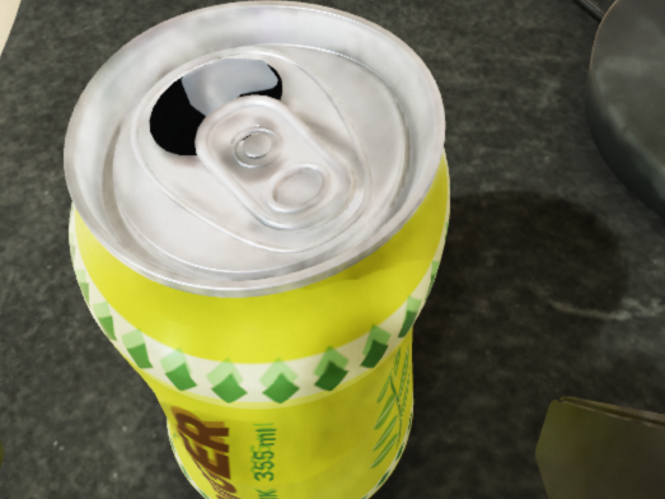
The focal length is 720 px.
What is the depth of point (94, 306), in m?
0.106
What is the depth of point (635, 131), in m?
0.221
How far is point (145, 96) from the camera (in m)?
0.111
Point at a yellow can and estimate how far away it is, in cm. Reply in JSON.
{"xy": [312, 134], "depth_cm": 10.3}
